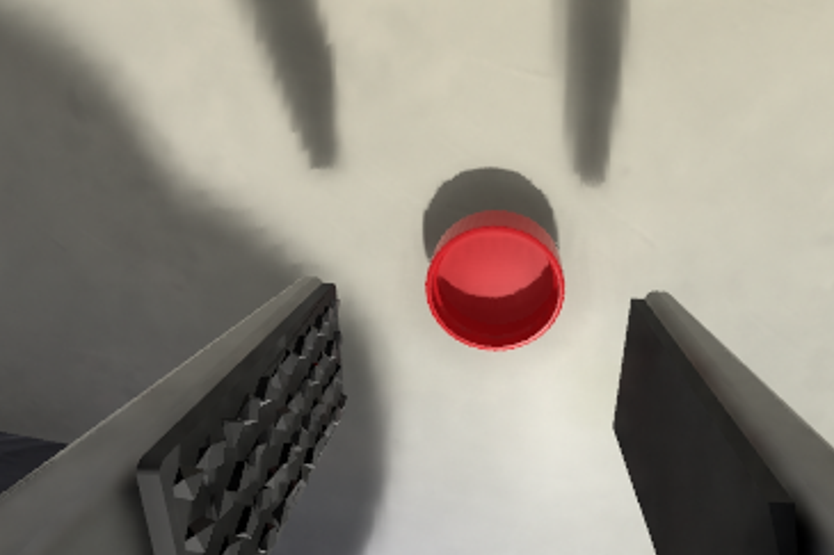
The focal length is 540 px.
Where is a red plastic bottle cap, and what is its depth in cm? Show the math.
Location: (496, 277)
Opposite edges: (494, 210), (494, 351)
Size in pixels = 351 - 210 = 141 px
True size: about 3.2 cm
Distance = focal length * true size / size in pixels = 540 * 3.2 / 141 = 12.3 cm
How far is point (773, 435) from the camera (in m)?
0.048
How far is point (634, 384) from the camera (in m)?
0.082
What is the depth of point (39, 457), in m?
0.150
